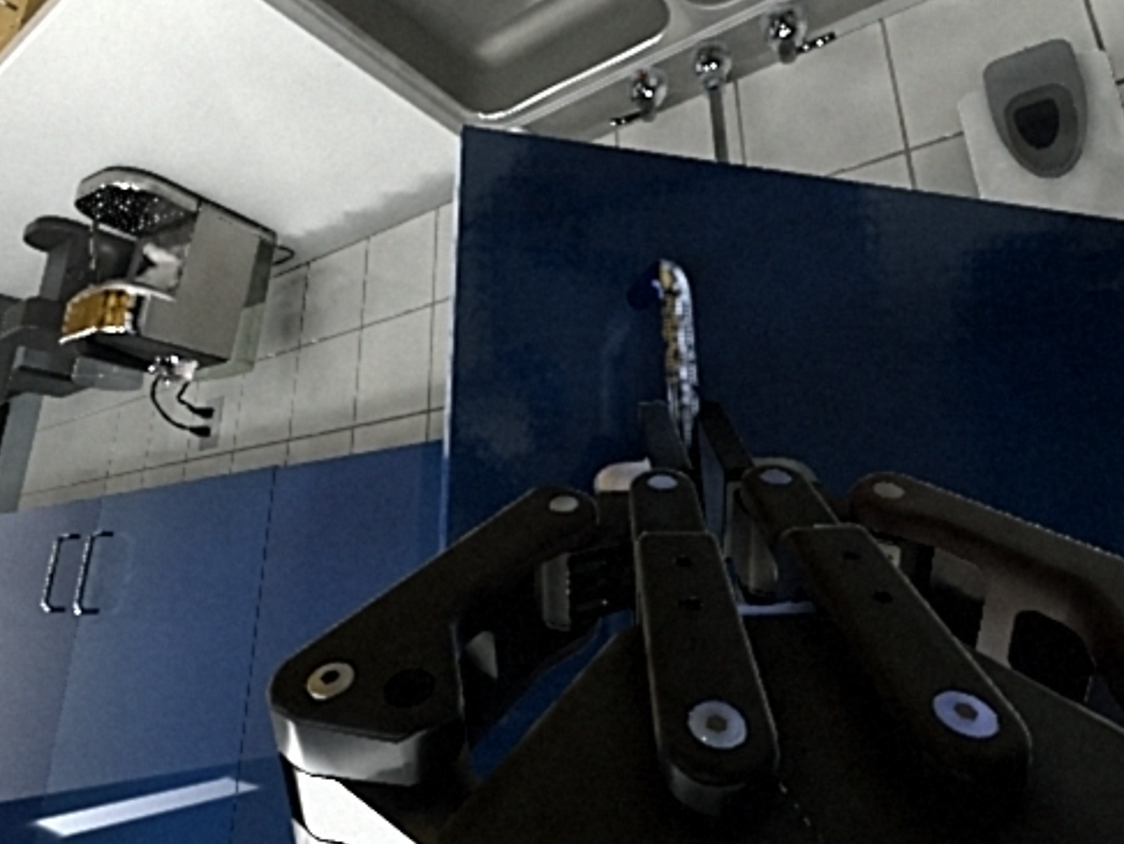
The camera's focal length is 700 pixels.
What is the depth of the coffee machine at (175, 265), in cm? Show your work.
Real span ≈ 30.4 cm
Edge pixels: (156, 355), (191, 192)
Apparent span = √((191 - 156)² + (355 - 192)²) = 167 px
Distance = focal length · real span / apparent span = 700 · 30.4 / 167 = 127.4 cm
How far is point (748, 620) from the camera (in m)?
0.095
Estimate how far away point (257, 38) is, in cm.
93.4
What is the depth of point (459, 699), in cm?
8.2
